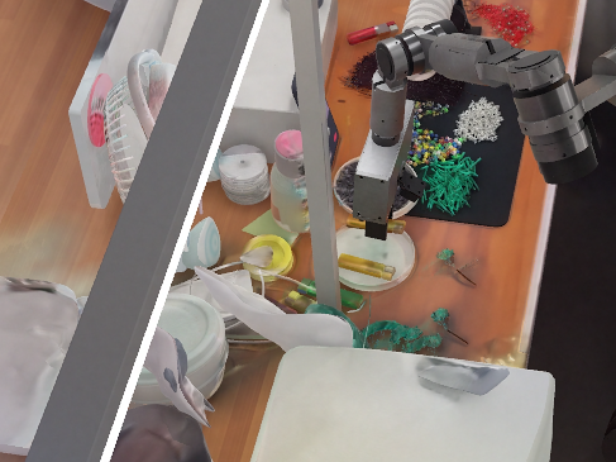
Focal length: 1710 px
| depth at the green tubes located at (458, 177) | 2.36 m |
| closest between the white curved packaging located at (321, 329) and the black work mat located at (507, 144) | The white curved packaging |
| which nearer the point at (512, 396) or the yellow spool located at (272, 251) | The point at (512, 396) |
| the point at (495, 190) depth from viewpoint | 2.35 m |
